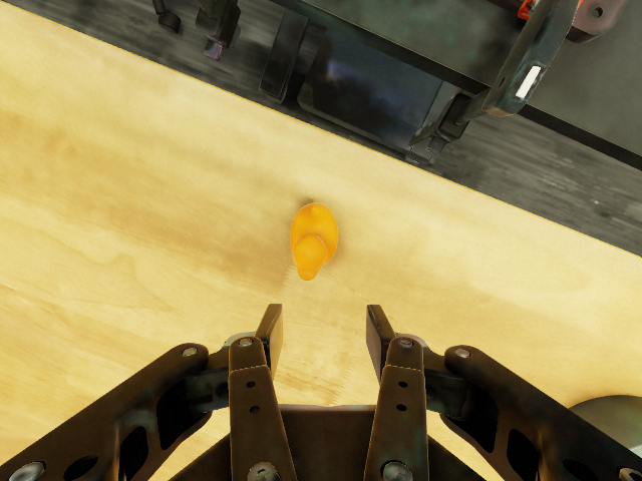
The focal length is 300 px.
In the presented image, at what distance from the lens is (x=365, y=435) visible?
2.87 inches

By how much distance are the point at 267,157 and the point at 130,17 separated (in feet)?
3.38

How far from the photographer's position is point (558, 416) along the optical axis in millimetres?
76

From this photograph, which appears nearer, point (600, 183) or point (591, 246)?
point (591, 246)

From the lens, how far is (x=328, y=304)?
25.5 centimetres

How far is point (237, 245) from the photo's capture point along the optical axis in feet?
0.82

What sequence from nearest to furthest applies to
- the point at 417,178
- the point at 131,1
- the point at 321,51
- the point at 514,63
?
the point at 514,63 < the point at 417,178 < the point at 321,51 < the point at 131,1

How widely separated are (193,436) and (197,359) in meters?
0.26

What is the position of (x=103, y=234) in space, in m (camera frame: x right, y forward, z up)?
(-0.184, 0.254, 0.005)

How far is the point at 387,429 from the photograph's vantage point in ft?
0.22

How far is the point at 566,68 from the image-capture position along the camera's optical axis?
0.20m

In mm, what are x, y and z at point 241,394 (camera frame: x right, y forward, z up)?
(-21, 77, -40)

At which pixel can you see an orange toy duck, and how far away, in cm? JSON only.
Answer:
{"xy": [308, 221], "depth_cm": 21.6}

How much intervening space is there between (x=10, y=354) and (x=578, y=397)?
1.699ft

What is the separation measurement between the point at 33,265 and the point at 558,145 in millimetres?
1191

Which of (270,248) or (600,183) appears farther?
(600,183)

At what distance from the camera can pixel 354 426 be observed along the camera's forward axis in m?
0.08

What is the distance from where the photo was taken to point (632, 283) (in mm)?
237
